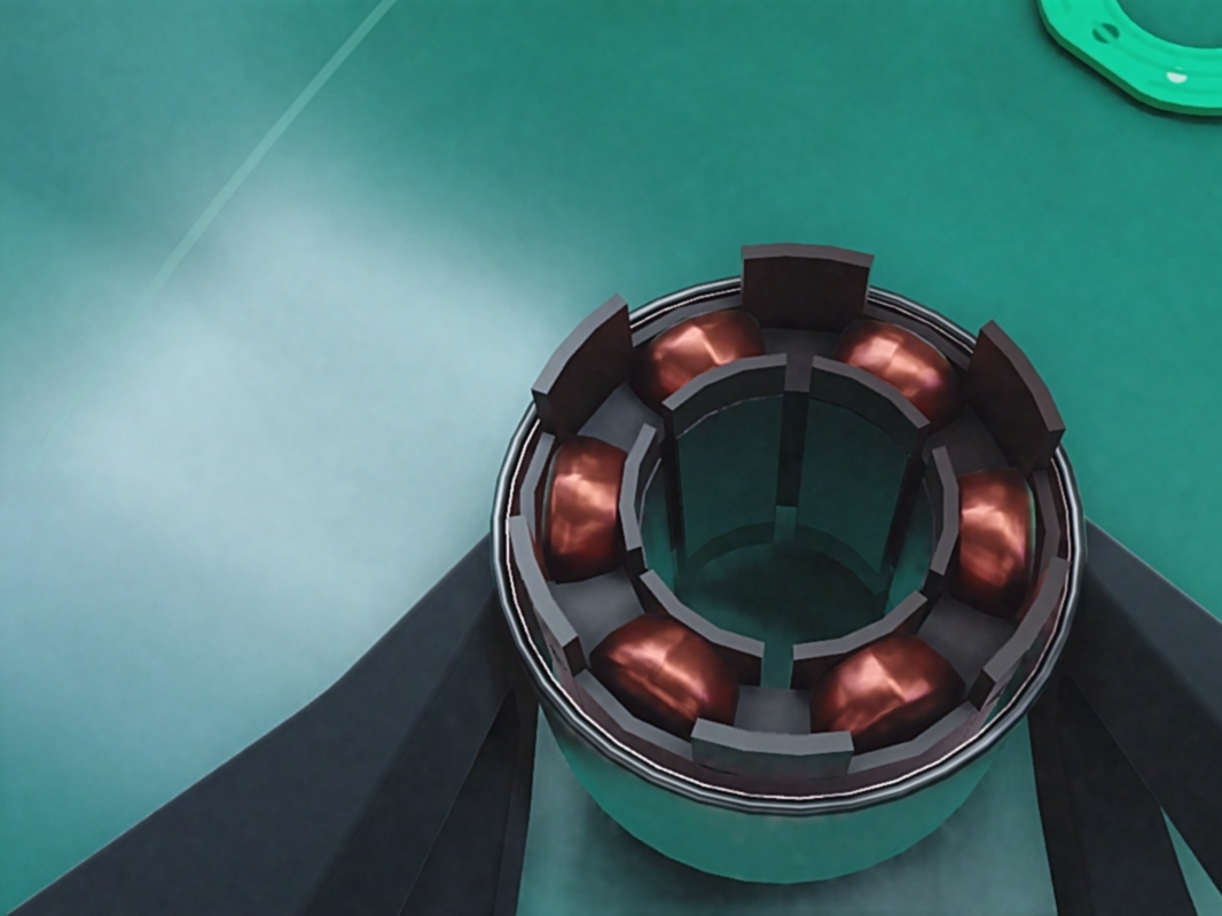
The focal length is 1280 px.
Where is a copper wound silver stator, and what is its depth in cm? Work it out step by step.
Location: (944, 429)
Endpoints: (693, 285), (907, 849)
Apparent span = sqrt((907 - 693)^2 + (849 - 285)^2) = 603 px
True span: about 4.9 cm
Distance from the camera = focal length * true span / apparent span = 1280 * 4.9 / 603 = 10.4 cm
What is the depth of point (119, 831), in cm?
12.7
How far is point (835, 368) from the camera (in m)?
0.100
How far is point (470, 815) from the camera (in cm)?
10.2
